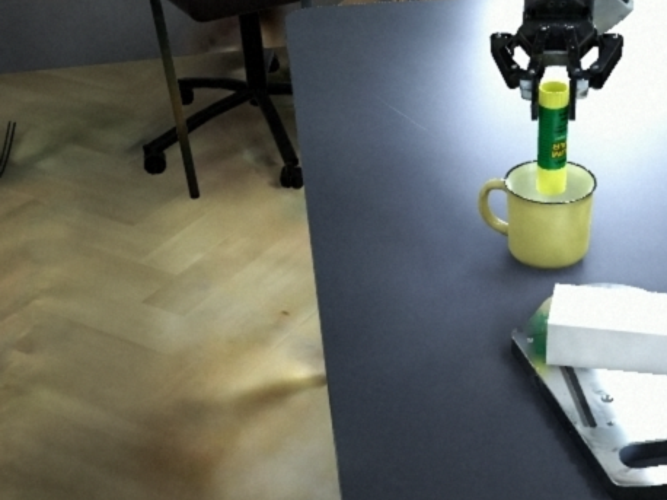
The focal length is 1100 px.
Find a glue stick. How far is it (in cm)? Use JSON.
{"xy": [555, 155], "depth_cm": 110.6}
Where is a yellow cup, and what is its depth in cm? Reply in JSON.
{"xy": [543, 236], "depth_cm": 113.1}
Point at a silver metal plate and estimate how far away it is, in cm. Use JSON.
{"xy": [580, 398], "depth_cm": 97.3}
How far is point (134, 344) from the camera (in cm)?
228.4
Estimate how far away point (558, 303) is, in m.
0.993
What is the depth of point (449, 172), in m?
1.344
